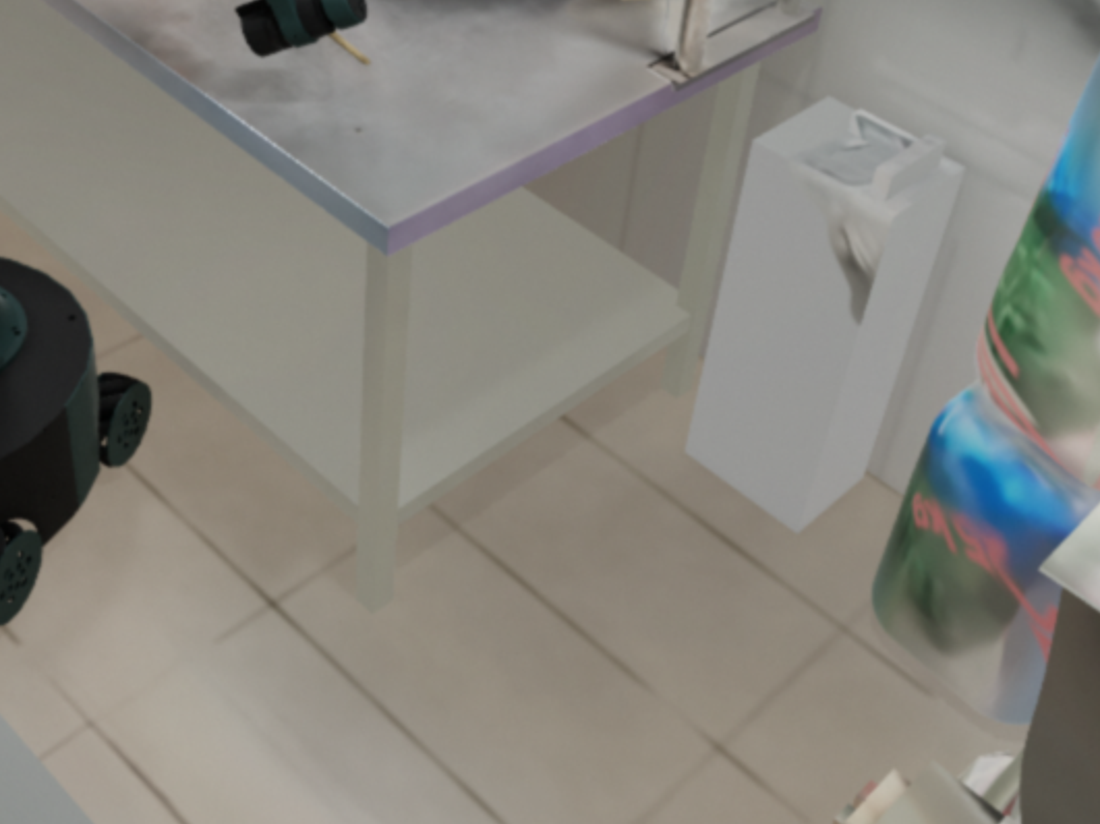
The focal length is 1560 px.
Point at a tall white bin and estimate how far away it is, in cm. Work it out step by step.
Location: (767, 390)
Edge pixels: (721, 284), (907, 345)
Size in pixels = √((907 − 721)² + (345 − 284)²) = 196 px
Real size ≈ 30.5 cm
Distance = focal length × real size ÷ size in pixels = 1560 × 30.5 ÷ 196 = 242.8 cm
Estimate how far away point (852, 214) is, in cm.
214.4
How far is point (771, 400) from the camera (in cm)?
240.8
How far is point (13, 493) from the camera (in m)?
2.12
